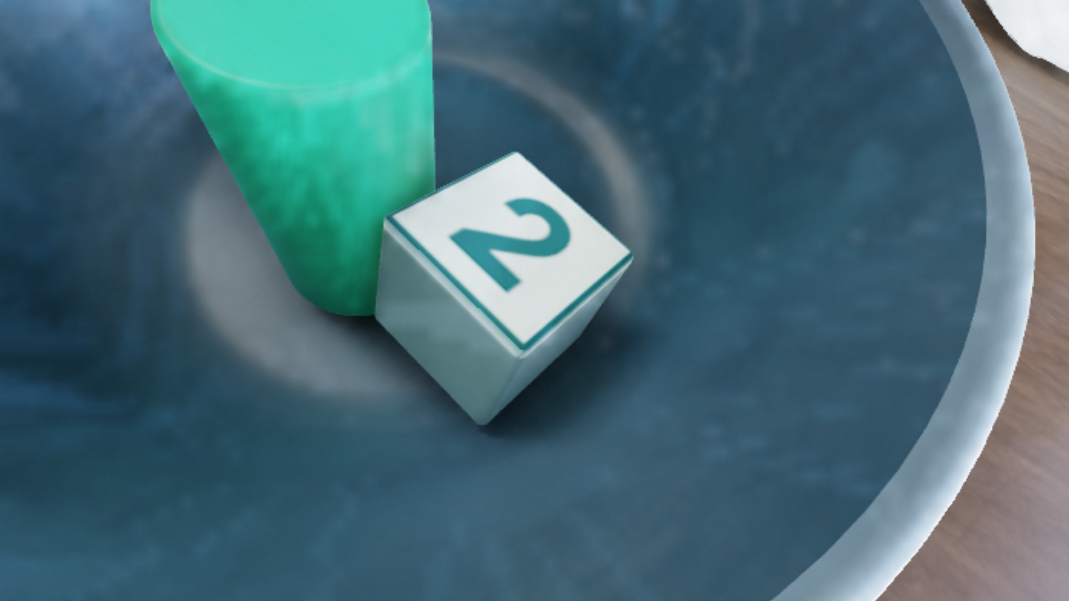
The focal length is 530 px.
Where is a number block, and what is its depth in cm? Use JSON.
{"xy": [483, 252], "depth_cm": 8.1}
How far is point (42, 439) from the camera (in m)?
0.067
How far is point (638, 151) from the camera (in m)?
0.136
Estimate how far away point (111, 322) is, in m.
0.092
